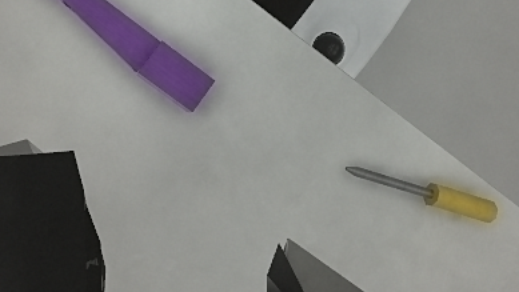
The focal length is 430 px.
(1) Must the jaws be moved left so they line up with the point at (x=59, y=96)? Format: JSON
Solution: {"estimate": true}
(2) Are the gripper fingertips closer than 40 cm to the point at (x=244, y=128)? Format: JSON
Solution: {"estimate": true}
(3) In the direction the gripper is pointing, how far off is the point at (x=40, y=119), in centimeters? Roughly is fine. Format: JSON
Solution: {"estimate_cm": 13}
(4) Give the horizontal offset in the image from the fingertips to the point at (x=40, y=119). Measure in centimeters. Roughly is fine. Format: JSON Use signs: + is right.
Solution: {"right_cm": -9}
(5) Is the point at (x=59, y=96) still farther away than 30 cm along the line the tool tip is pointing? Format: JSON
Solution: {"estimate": false}
